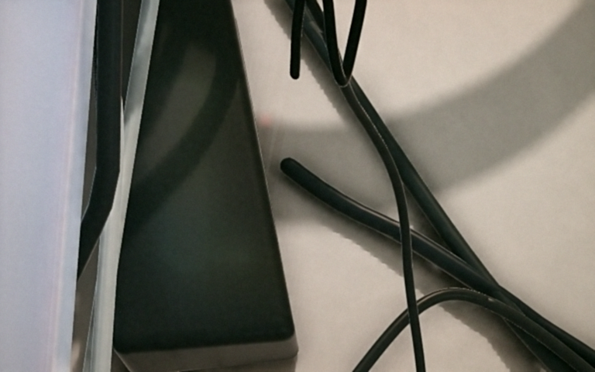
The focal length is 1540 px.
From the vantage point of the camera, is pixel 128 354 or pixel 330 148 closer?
pixel 128 354

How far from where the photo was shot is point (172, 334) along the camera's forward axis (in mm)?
489

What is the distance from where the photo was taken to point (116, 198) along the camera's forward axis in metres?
0.460

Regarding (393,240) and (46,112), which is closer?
(46,112)

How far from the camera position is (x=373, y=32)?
1.897 ft

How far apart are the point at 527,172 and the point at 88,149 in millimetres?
158

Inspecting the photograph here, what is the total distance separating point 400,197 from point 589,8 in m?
0.192

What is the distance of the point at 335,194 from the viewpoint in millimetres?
540

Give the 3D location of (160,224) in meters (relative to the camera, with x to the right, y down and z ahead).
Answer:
(-0.045, 0.013, 0.505)

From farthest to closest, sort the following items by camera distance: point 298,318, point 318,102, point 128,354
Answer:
point 318,102 > point 298,318 > point 128,354

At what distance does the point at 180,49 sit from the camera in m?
0.535

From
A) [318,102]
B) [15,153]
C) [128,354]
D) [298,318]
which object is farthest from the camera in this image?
[318,102]

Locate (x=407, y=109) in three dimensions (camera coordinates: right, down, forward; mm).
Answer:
(41, -28, 565)

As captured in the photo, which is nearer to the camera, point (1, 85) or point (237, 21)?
point (1, 85)

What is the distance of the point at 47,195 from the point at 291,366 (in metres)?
0.260

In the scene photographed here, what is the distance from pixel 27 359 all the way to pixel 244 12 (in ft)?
1.105

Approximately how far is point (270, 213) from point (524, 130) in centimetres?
10.9

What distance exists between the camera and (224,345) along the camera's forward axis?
19.44 inches

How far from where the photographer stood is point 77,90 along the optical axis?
0.945 ft

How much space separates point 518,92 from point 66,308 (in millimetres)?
321

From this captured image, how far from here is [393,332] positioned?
50.1cm

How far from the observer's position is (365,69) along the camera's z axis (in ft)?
1.873

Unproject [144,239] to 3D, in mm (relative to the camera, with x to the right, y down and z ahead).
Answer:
(-50, 17, 502)
